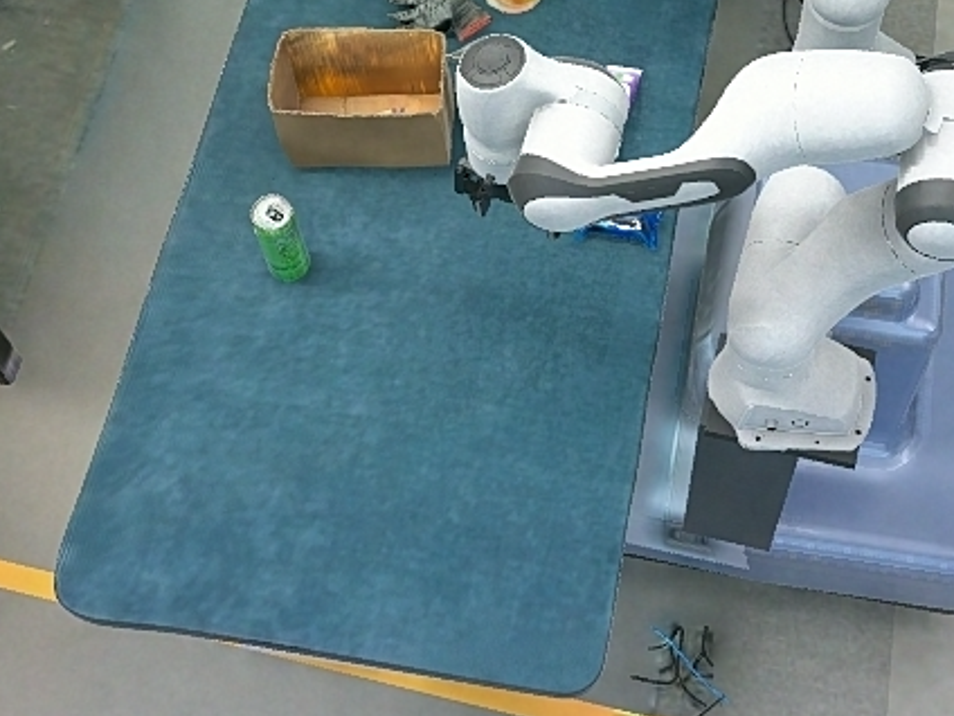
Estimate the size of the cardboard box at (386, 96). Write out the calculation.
Physical span ≈ 26.3 cm
Edge pixels: (267, 96), (454, 96)
Span in pixels = 454 - 267 = 187 px
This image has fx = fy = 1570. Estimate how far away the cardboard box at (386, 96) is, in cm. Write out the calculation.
Distance = focal length × physical span / span in pixels = 1570 × 26.3 / 187 = 220.8 cm
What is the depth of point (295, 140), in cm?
220.8
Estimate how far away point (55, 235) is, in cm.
310.3
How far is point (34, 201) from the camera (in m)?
3.138
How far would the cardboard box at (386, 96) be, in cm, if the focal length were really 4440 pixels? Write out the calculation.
Distance = focal length × physical span / span in pixels = 4440 × 26.3 / 187 = 624.4 cm
